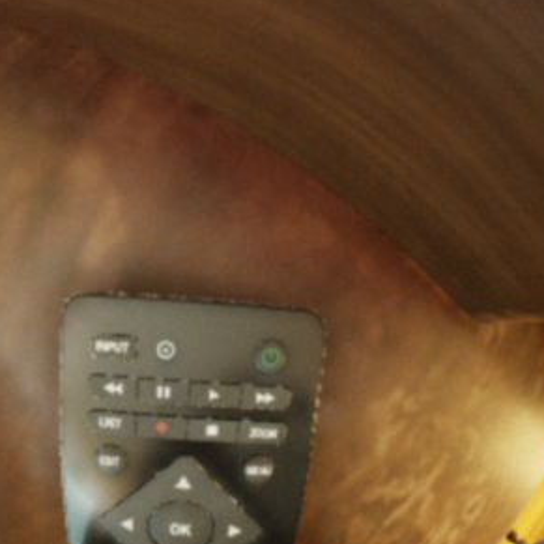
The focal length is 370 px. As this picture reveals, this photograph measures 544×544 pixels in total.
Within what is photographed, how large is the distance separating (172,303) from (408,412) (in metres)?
0.082

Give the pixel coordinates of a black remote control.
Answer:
(195, 468)

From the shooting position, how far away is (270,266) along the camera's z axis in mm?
101

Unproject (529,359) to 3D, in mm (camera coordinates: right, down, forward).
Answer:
(104, 28, 120)

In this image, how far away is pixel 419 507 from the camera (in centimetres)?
10.5

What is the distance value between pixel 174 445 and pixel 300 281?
0.055m

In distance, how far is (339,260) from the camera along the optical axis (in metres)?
0.105

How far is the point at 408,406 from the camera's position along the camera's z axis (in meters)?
0.106

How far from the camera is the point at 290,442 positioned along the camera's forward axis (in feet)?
0.233

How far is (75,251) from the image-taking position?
0.296ft

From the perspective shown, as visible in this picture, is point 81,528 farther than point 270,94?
No

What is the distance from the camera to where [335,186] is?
0.103 m

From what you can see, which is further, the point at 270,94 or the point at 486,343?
the point at 486,343

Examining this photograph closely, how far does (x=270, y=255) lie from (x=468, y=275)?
0.183 feet

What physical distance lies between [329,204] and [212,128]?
40 millimetres

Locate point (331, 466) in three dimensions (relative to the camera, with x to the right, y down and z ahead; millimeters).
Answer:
(20, 57, 99)

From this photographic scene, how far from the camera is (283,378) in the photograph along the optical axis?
0.072 metres

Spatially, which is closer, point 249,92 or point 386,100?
point 386,100
